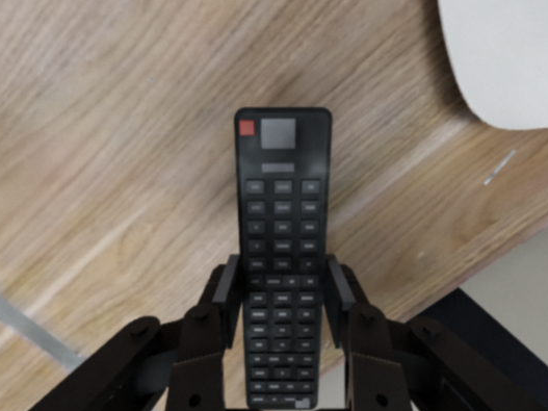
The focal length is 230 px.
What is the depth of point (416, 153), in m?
0.164
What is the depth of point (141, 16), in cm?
14.4
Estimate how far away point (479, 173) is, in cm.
16.8
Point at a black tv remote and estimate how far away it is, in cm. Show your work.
Pixel: (269, 188)
Edges: (240, 258), (325, 258)
Apparent size = 325 - 240 = 85 px
Actual size ~ 4.0 cm
Distance = focal length * actual size / apparent size = 230 * 4.0 / 85 = 10.8 cm
